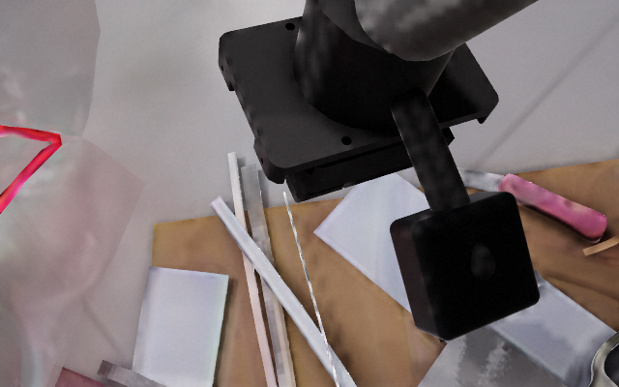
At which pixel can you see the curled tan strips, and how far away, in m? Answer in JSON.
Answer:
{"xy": [589, 250], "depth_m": 0.385}

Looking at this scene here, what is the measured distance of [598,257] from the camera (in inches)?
15.13

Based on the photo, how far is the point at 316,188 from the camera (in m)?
0.247

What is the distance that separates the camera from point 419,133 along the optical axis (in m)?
0.212

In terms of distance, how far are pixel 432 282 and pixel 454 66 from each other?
4.01 inches

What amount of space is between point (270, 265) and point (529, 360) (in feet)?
0.580

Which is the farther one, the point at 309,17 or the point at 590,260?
the point at 590,260

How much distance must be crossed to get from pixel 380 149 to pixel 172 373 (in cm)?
26.8

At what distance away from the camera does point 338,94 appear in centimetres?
22.1

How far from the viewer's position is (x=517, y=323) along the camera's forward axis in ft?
1.255

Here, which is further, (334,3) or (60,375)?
(60,375)

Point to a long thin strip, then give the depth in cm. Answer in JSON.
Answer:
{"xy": [253, 301], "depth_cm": 42.8}

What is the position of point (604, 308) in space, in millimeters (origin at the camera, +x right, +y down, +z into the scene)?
(180, 70, 375)

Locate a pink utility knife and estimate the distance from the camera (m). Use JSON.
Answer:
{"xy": [520, 188], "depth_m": 0.402}

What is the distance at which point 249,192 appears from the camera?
458 millimetres

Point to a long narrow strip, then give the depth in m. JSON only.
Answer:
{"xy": [286, 300], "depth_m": 0.411}

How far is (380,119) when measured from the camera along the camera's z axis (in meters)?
0.230

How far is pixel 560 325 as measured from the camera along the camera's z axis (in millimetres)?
376

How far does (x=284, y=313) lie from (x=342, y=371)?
0.064 m

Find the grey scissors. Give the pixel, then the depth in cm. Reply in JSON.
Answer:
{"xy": [598, 372], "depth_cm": 34.9}

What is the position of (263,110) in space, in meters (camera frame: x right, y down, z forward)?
(-0.017, -0.031, 0.231)

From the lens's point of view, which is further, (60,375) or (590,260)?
(60,375)
